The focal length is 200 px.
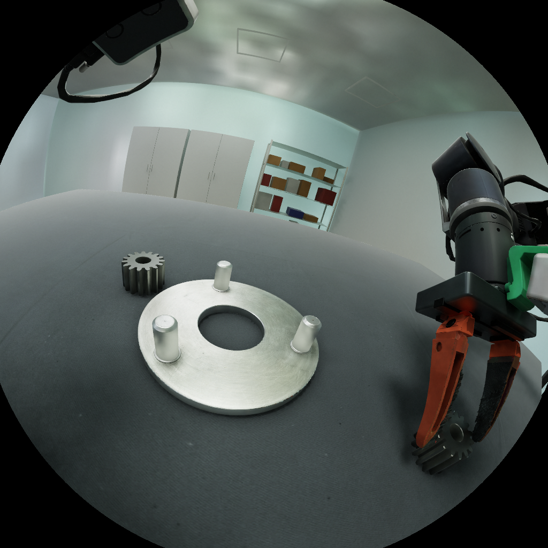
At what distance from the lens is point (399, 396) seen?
4.71 inches

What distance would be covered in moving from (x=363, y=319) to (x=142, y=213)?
0.476 metres

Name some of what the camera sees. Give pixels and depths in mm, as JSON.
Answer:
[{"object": "silver carrier plate", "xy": [180, 345], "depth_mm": 112}]

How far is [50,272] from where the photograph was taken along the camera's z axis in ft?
0.392

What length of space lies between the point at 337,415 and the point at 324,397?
0.015 m

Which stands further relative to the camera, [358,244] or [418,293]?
[358,244]

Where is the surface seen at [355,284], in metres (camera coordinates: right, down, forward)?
(0.138, 0.018, 0.324)

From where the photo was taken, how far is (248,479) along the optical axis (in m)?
0.057

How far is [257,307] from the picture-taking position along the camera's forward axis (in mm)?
176

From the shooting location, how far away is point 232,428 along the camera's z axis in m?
0.081

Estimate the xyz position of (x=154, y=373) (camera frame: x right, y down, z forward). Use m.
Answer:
(-0.065, 0.054, 0.088)

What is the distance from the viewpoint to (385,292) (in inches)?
12.95

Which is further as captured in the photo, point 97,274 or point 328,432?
point 97,274

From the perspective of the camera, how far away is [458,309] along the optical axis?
0.263ft

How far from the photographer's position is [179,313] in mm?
138

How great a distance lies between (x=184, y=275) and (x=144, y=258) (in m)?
0.051

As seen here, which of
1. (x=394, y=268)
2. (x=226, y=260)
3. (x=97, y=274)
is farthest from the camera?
(x=394, y=268)

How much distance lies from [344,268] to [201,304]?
0.306m
